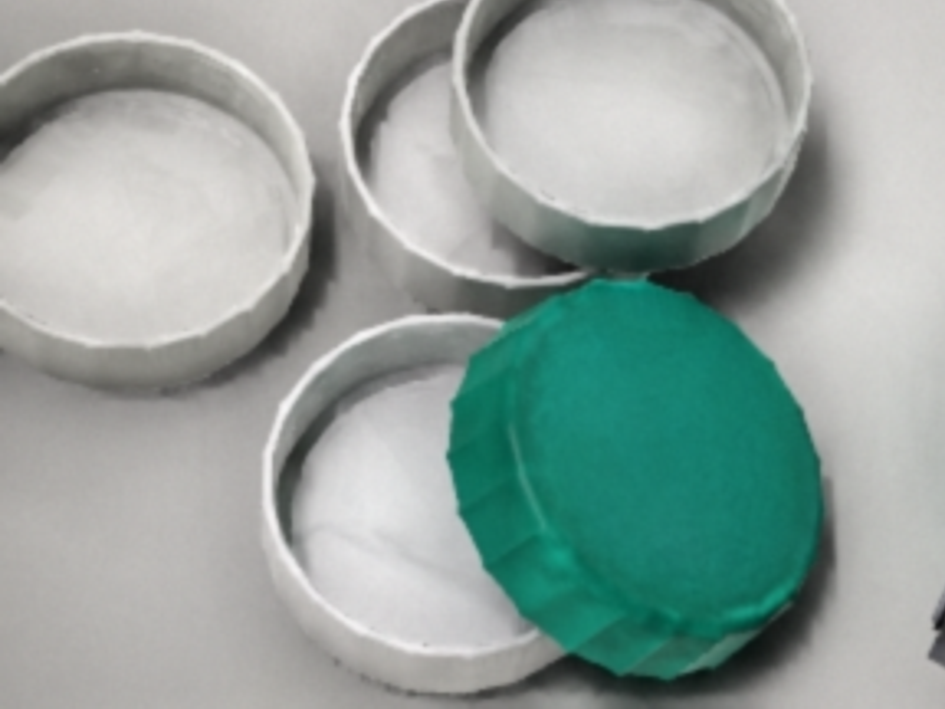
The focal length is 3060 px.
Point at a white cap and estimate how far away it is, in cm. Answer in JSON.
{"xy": [628, 126], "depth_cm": 34.3}
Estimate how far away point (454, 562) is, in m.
0.327
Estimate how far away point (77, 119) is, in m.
0.346
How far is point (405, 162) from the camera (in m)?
0.350
